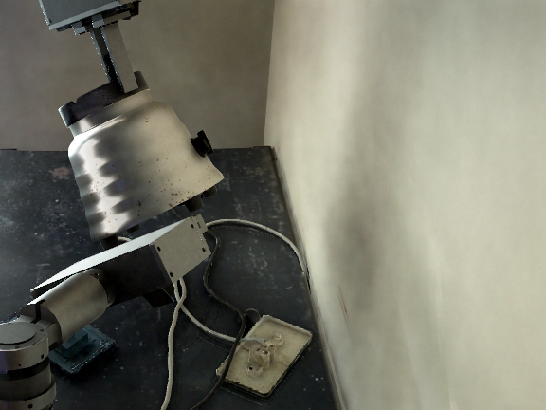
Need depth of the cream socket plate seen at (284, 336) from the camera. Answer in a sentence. It's roughly 1.20 metres from the lens.
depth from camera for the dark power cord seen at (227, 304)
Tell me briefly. Maybe 1.23 metres.
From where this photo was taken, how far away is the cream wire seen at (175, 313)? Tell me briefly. 1.22 metres or so.
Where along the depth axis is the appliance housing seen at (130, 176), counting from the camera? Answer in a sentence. It's 1.11 metres away.
